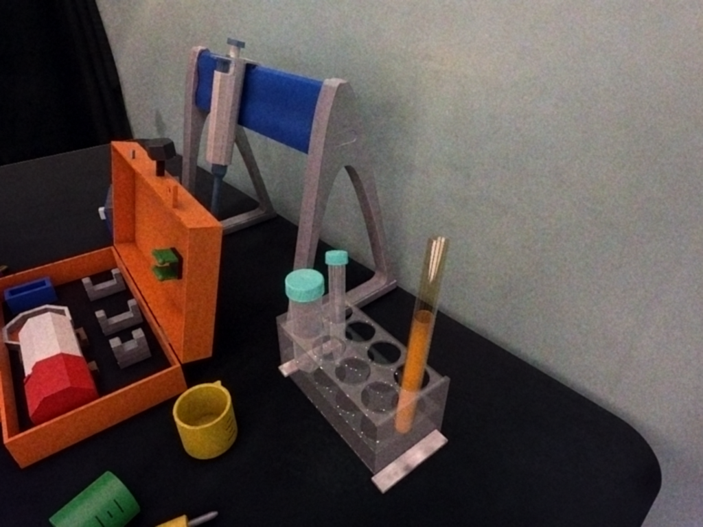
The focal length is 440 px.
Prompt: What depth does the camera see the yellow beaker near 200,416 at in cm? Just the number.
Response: 42

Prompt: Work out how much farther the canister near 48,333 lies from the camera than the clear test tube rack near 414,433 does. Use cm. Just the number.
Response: 7

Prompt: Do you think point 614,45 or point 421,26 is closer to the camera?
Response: point 614,45

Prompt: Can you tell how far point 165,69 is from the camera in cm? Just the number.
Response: 92

